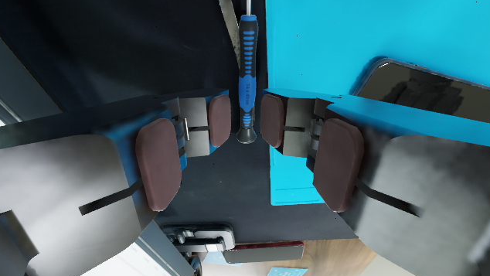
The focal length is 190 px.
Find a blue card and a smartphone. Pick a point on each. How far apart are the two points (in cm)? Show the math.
Blue card: at (278, 273), depth ≈ 49.2 cm
Smartphone: at (273, 250), depth ≈ 37.6 cm
Gap in the image plane ≈ 11.9 cm
Depth gap = 49.2 - 37.6 = 11.6 cm
Distance = sqrt(gap in the image plane^2 + depth gap^2) = sqrt(11.9^2 + 11.6^2) = 16.6 cm
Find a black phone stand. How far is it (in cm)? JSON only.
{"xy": [206, 234], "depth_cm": 32.2}
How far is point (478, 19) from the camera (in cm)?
13.1
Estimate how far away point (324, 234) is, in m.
0.346
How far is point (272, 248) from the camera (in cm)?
37.2
